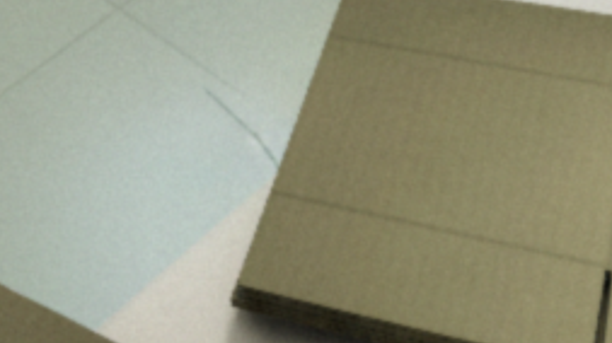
What distance separates the point at (518, 312) from the point at (538, 47)? (in centimeters) Answer in JSON.
=> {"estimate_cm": 13.4}
Less than 26 centimeters from the camera: is that where the point at (339, 71) is? Answer in JSON.
=> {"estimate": false}
how far is it the point at (448, 160) to the point at (344, 184)
(in centimeters) Answer in JSON.
=> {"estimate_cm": 4.4}
Give me the depth of the point at (344, 184). (in centimeters) Answer in JSON.
=> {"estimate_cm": 45.3}
What's the distance to the point at (608, 102) from the camera position? (in centimeters) Answer in JSON.
=> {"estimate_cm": 47.6}
How far from the camera would you say the point at (448, 160) is? (in centimeters) Answer in JSON.
=> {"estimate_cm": 45.9}
